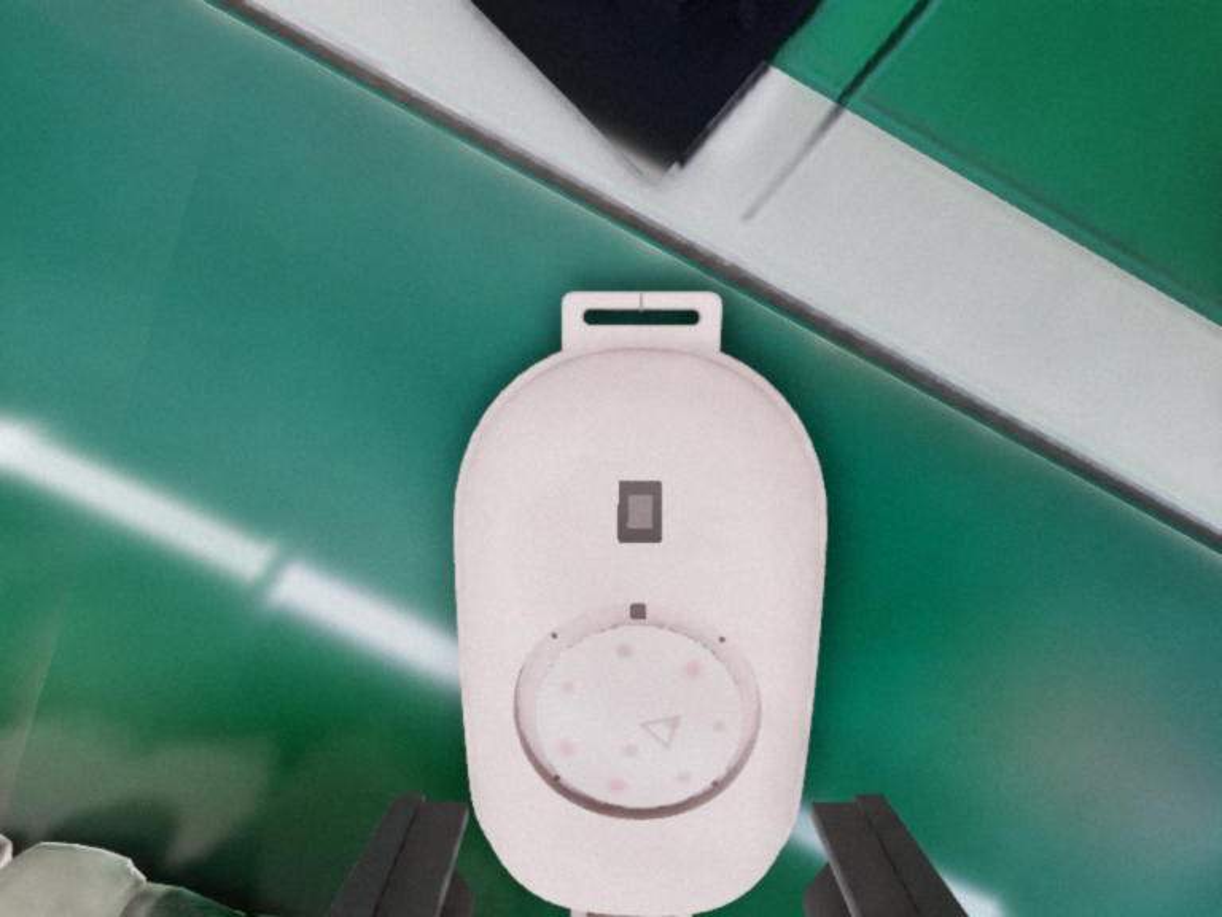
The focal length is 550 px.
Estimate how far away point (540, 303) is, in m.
0.142
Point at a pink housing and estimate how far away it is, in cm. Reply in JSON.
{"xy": [689, 472], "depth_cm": 12.3}
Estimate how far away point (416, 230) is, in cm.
13.9
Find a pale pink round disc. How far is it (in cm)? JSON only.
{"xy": [611, 698], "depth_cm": 12.9}
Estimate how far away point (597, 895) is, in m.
0.152
